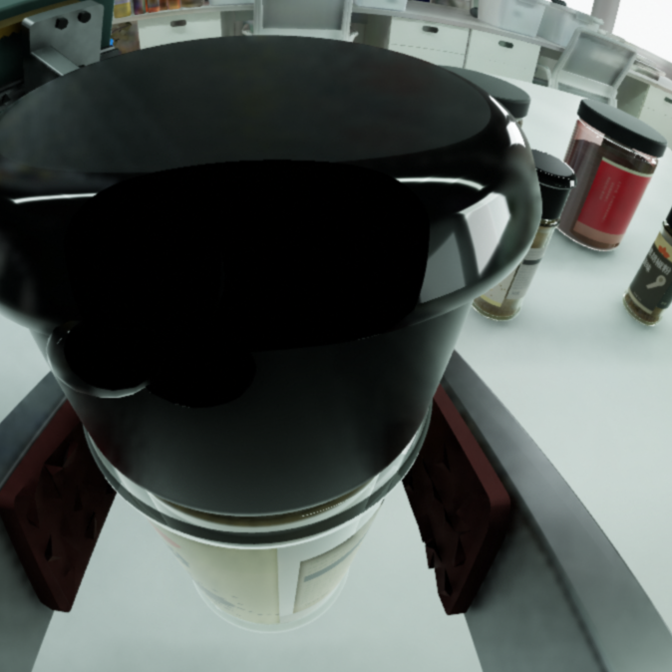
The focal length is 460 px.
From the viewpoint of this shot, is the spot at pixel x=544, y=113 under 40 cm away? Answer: No.
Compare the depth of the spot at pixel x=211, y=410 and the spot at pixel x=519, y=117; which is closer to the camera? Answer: spot at pixel x=211, y=410
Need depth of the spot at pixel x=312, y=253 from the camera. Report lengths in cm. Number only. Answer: 2.3
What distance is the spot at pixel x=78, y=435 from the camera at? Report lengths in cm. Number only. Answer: 4.4
